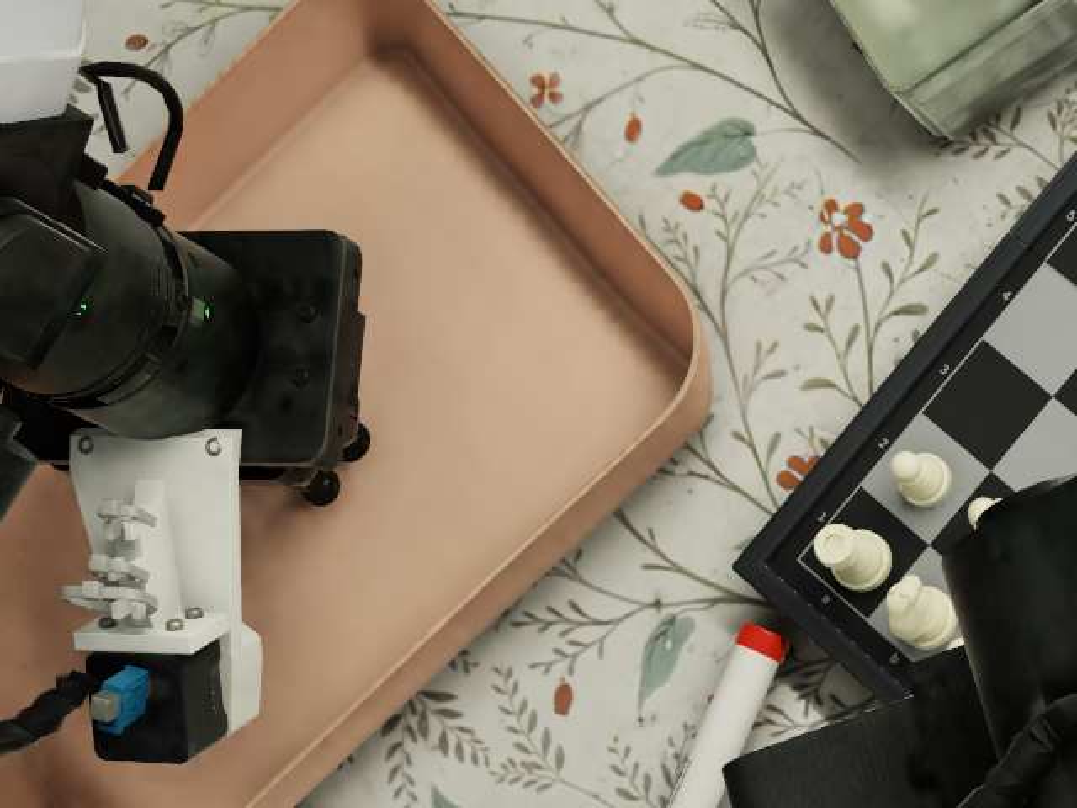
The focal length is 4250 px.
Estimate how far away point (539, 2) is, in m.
1.314
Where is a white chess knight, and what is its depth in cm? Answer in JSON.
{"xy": [933, 608], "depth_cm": 118.8}
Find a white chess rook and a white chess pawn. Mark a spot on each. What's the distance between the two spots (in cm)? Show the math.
White chess rook: at (857, 568), depth: about 119.7 cm
White chess pawn: at (921, 485), depth: about 119.7 cm
Offset in the image plane: about 2.9 cm
Depth offset = 119.7 - 119.7 = 0.0 cm
Total distance = sqrt(offset in the image plane^2 + depth offset^2) = sqrt(2.9^2 + 0.0^2) = 2.9 cm
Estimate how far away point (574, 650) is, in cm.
126.0
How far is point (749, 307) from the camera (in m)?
1.264
